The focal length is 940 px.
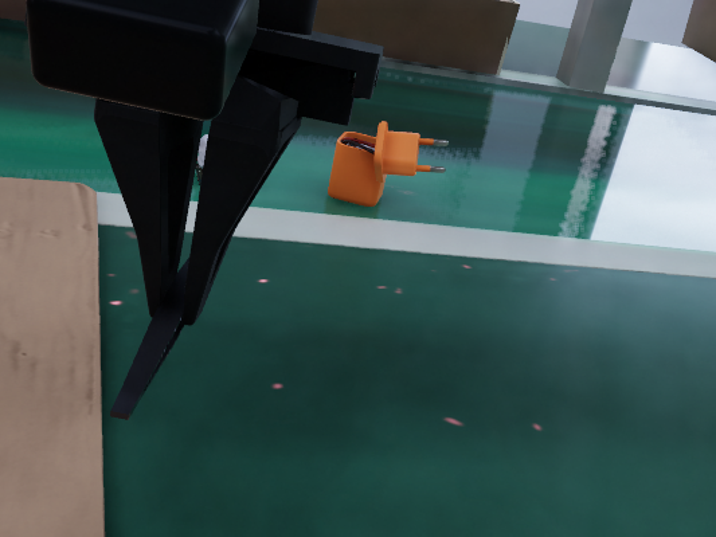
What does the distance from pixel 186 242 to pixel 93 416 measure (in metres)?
0.161

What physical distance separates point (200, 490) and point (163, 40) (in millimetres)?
164

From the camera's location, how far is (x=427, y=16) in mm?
918

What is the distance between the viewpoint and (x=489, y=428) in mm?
371

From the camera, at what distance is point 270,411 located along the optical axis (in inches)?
13.90

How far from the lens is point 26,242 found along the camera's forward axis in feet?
1.405

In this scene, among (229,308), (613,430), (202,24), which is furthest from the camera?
(229,308)

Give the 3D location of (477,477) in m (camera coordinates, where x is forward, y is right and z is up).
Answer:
(0.341, 0.043, -0.075)

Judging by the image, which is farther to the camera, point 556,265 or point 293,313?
point 556,265

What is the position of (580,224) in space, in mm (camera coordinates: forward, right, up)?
(626, 148, 29)

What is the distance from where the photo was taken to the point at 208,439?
0.330 metres

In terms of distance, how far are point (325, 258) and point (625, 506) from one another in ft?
0.672

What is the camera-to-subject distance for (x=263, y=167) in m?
0.277

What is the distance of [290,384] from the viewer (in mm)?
372

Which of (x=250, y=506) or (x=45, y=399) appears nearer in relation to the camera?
(x=250, y=506)

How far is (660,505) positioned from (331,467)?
0.123m

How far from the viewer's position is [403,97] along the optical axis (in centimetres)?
84.0
